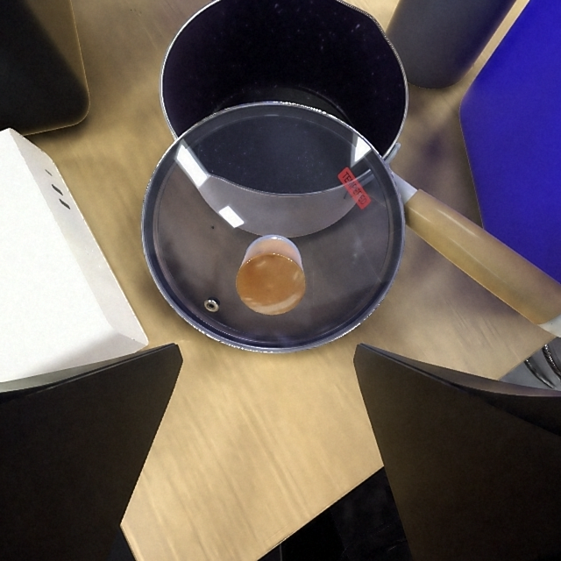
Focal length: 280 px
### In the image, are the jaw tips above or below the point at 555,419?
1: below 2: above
2

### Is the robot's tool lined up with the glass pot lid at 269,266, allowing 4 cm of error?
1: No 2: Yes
2

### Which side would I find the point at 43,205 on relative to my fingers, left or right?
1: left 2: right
1

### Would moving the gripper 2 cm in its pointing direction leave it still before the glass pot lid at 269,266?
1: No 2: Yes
2

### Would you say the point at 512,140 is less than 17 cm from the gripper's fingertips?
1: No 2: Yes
1

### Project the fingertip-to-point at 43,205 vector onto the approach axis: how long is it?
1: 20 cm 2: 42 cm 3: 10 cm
3

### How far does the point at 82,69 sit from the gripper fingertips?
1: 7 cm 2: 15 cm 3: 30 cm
3

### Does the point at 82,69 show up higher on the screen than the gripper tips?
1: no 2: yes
2

